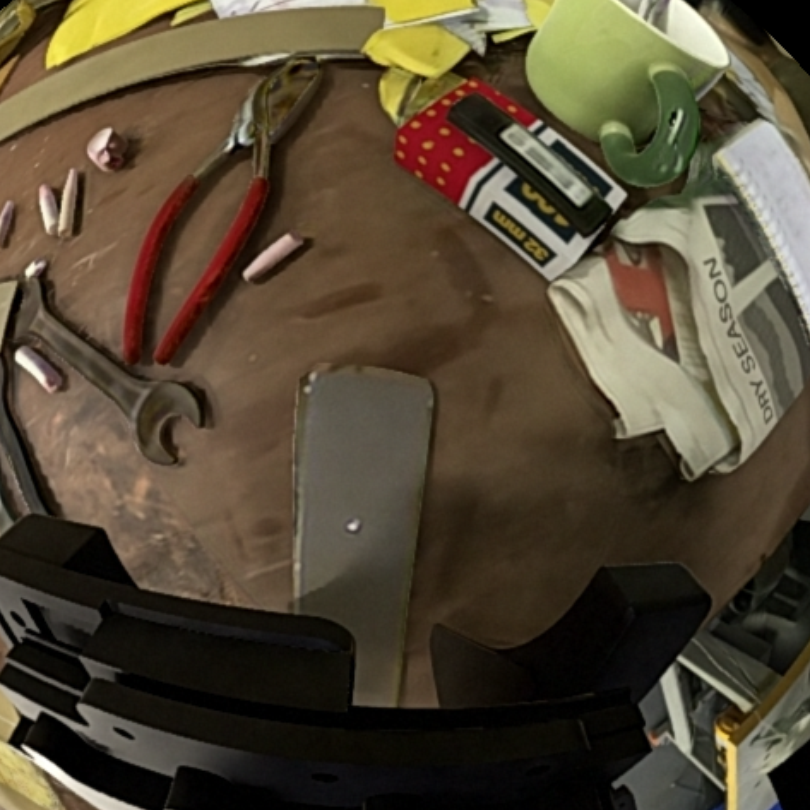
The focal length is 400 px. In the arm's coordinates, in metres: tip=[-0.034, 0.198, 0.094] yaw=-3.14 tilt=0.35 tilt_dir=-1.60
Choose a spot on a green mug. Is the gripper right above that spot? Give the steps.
Green mug: pixel (624, 103)
Spot straight below the gripper: (350, 618)
Error right in the image ~ 0.110 m
Error up in the image ~ 0.251 m
Image right, in the arm's axes = (cos(yaw), sin(yaw)) = (cos(-3.14), sin(-3.14)) = (-1.000, -0.002)
Image up, in the arm's axes = (-sin(yaw), cos(yaw)) = (0.002, -1.000)
Move = error right * image right + error up * image up = 0.110 * (-1.000, -0.002) + 0.251 * (0.002, -1.000) = (-0.109, -0.251) m
Goal = tip + move = (-0.034, 0.198) + (-0.109, -0.251) = (-0.143, -0.053) m
Distance to move = sqrt((-0.109)**2 + (-0.251)**2) = 0.274 m
Lined up (within 0.02 m)? 0.274 >= 0.02, so no
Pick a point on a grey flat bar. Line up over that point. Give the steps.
Grey flat bar: pixel (350, 447)
Spot straight below the gripper: (350, 618)
Error right in the image ~ -0.005 m
Error up in the image ~ 0.072 m
Image right, in the arm's axes = (cos(yaw), sin(yaw)) = (cos(-3.14), sin(-3.14)) = (-1.000, -0.002)
Image up, in the arm's axes = (-sin(yaw), cos(yaw)) = (0.002, -1.000)
Move = error right * image right + error up * image up = -0.005 * (-1.000, -0.002) + 0.072 * (0.002, -1.000) = (0.005, -0.072) m
Goal = tip + move = (-0.034, 0.198) + (0.005, -0.072) = (-0.029, 0.126) m
Distance to move = sqrt(0.005**2 + (-0.072)**2) = 0.072 m
Lined up before the move (within 0.02 m)? 0.072 >= 0.02, so no
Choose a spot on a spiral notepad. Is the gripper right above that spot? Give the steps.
Spiral notepad: pixel (773, 250)
Spot straight below the gripper: (350, 618)
Error right in the image ~ 0.233 m
Error up in the image ~ 0.213 m
Image right, in the arm's axes = (cos(yaw), sin(yaw)) = (cos(-3.14), sin(-3.14)) = (-1.000, -0.002)
Image up, in the arm's axes = (-sin(yaw), cos(yaw)) = (0.002, -1.000)
Move = error right * image right + error up * image up = 0.233 * (-1.000, -0.002) + 0.213 * (0.002, -1.000) = (-0.233, -0.213) m
Goal = tip + move = (-0.034, 0.198) + (-0.233, -0.213) = (-0.267, -0.015) m
Distance to move = sqrt((-0.233)**2 + (-0.213)**2) = 0.316 m
Lined up (within 0.02 m)? 0.316 >= 0.02, so no
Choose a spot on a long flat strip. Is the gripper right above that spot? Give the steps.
Long flat strip: pixel (209, 36)
Spot straight below the gripper: (350, 618)
Error right in the image ~ -0.110 m
Error up in the image ~ 0.305 m
Image right, in the arm's axes = (cos(yaw), sin(yaw)) = (cos(-3.14), sin(-3.14)) = (-1.000, -0.002)
Image up, in the arm's axes = (-sin(yaw), cos(yaw)) = (0.002, -1.000)
Move = error right * image right + error up * image up = -0.110 * (-1.000, -0.002) + 0.305 * (0.002, -1.000) = (0.111, -0.305) m
Goal = tip + move = (-0.034, 0.198) + (0.111, -0.305) = (0.077, -0.107) m
Distance to move = sqrt(0.111**2 + (-0.305)**2) = 0.325 m
Lined up (within 0.02 m)? 0.325 >= 0.02, so no
